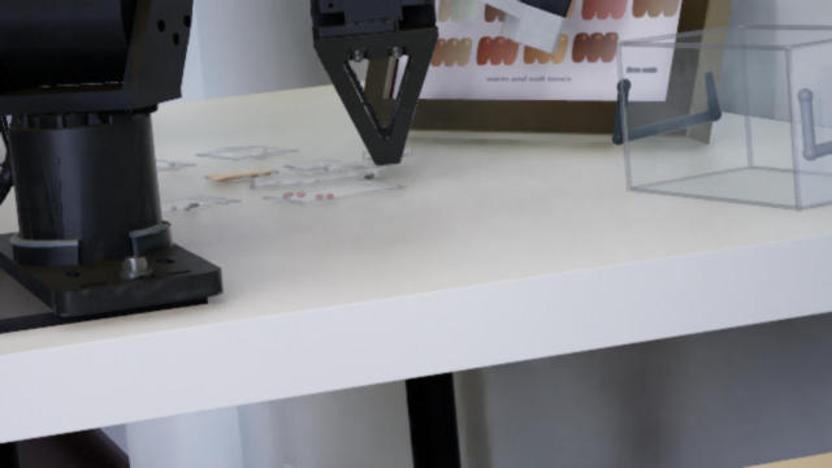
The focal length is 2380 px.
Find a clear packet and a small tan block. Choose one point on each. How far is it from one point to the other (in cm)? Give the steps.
Clear packet: pixel (235, 156), depth ≈ 146.6 cm
Small tan block: pixel (242, 173), depth ≈ 137.1 cm
Offset in the image plane ≈ 1.7 cm
Depth offset = 146.6 - 137.1 = 9.5 cm
Straight-line distance = √(offset in the image plane² + depth offset²) = √(1.7² + 9.5²) = 9.7 cm
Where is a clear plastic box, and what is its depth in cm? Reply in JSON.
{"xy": [755, 143], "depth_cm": 109.2}
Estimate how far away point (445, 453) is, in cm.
195.4
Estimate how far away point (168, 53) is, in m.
1.03
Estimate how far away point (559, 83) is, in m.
1.42
